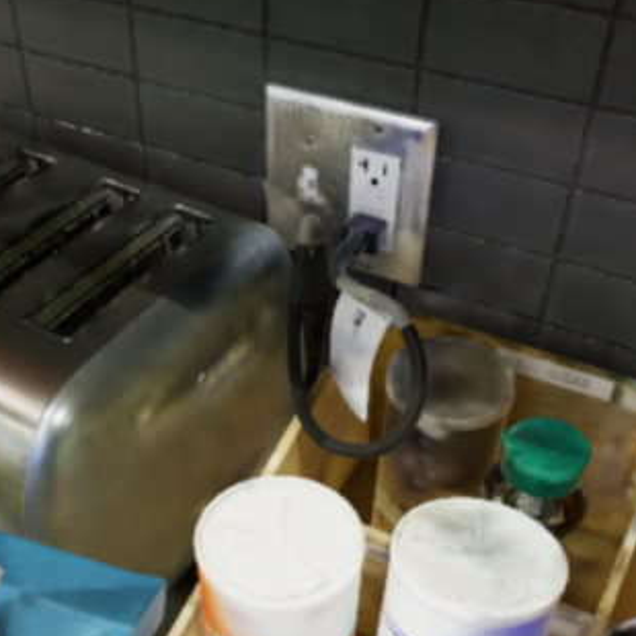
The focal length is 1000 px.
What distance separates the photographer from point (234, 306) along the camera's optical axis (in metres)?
0.584

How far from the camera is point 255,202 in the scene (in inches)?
27.63

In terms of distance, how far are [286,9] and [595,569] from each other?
403mm

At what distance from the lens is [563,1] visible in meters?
0.540

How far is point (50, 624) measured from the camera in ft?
1.089

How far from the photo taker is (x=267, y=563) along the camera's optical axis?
43.7 cm

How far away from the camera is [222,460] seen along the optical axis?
62.9cm

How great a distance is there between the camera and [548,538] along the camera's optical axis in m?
0.455

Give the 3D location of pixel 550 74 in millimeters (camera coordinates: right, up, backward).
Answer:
(121, 126, -563)

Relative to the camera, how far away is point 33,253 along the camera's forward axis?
0.601 meters

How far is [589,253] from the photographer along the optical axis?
0.609m

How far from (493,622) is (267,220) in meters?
0.363

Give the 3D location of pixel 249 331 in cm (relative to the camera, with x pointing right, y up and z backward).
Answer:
(-4.2, -0.9, -60.6)

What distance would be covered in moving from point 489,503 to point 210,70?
13.44 inches

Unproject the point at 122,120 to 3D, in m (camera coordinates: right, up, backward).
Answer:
(-0.138, 0.136, -0.716)
